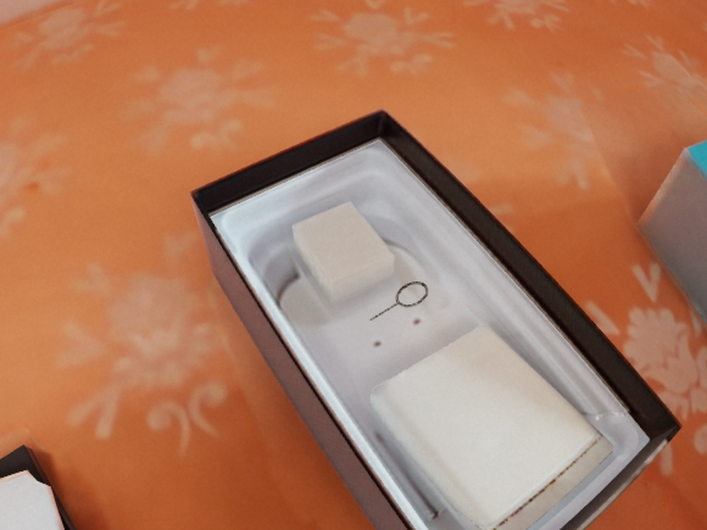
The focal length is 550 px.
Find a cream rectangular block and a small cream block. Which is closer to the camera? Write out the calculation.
Cream rectangular block: pixel (511, 470), depth ~ 15.5 cm
Small cream block: pixel (340, 260), depth ~ 21.1 cm
Compare the depths: 15.5 < 21.1
Closer: cream rectangular block
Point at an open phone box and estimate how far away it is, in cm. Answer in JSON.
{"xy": [280, 356], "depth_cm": 18.6}
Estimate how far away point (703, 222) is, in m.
0.22
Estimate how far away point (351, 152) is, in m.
0.25
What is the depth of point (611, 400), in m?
0.17
